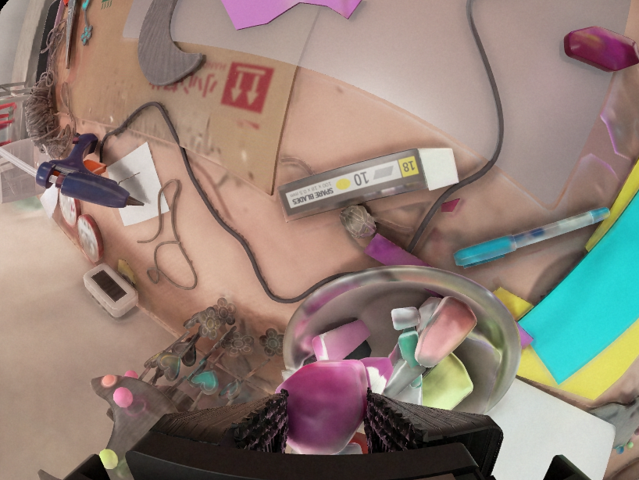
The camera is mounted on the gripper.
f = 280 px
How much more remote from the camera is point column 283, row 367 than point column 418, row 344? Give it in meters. 0.111
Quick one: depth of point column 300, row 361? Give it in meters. 0.200
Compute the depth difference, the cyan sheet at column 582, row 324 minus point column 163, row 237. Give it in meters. -0.117
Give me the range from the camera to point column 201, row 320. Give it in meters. 0.221
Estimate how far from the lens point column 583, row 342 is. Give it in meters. 0.157
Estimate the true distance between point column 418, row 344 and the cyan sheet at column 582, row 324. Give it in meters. 0.153
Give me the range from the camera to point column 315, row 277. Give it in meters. 0.227
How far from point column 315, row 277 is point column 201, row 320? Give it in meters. 0.105
